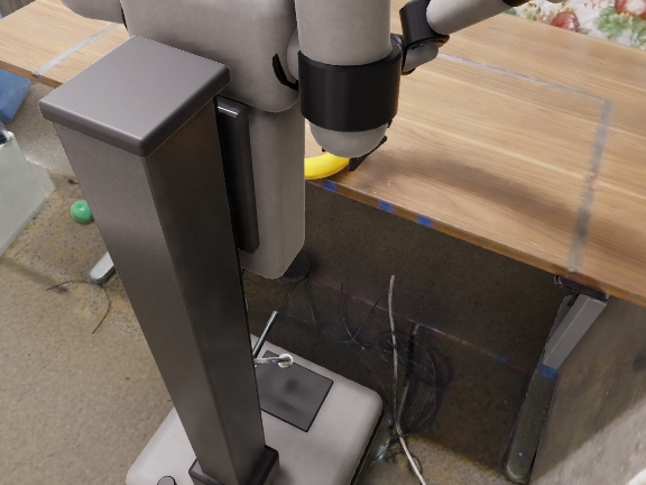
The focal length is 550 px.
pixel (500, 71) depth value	3.8 feet
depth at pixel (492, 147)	3.3 feet
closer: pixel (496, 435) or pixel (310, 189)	pixel (496, 435)
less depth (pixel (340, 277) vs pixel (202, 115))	pixel (202, 115)
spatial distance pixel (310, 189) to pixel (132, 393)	3.2 feet
